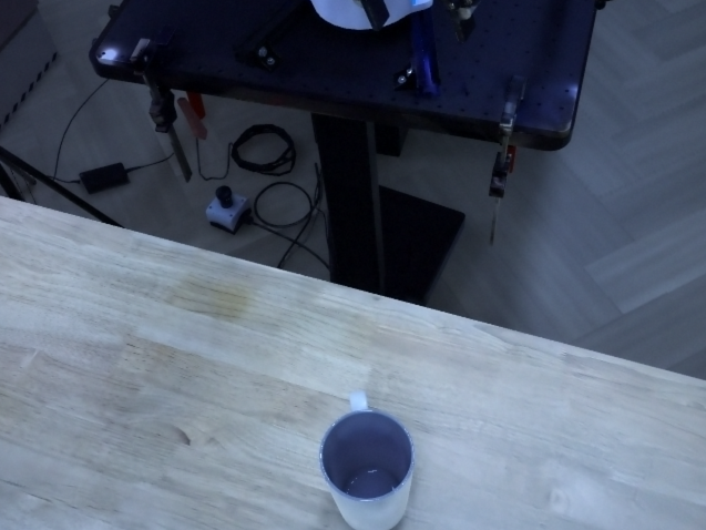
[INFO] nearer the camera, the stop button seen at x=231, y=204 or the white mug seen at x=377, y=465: the white mug
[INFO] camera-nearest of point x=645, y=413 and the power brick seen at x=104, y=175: point x=645, y=413
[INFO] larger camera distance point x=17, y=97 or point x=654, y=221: point x=17, y=97
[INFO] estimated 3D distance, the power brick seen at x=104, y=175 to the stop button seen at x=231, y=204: 36 cm
